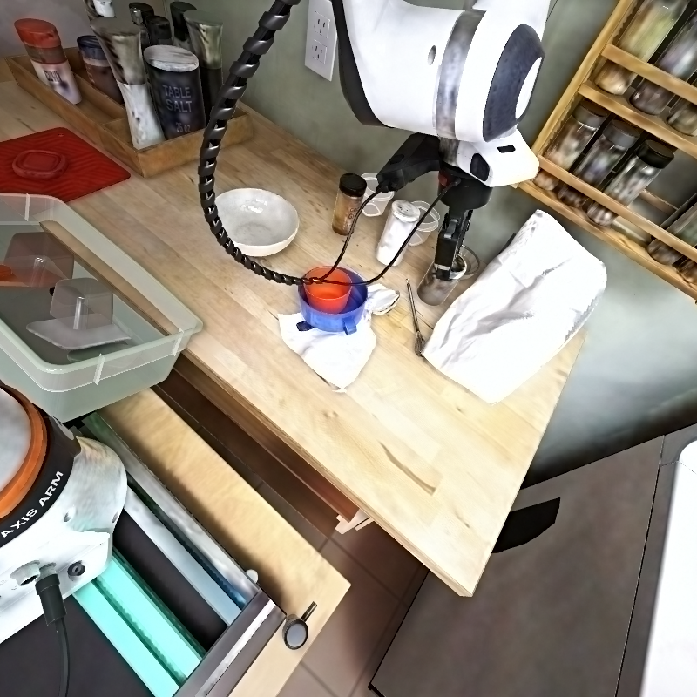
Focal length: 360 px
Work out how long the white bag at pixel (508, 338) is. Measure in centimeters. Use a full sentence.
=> Taking its longest dimension, the white bag at pixel (508, 338) measures about 26.7 cm.
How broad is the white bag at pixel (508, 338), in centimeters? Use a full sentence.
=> Measured across, the white bag at pixel (508, 338) comes to 16.2 cm.
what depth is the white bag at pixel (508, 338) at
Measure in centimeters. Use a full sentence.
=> From where the picture was taken, the white bag at pixel (508, 338) is about 49.4 cm away.
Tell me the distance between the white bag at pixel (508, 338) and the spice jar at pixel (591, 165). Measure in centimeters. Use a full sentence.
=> The actual distance between the white bag at pixel (508, 338) and the spice jar at pixel (591, 165) is close to 25.4 cm.
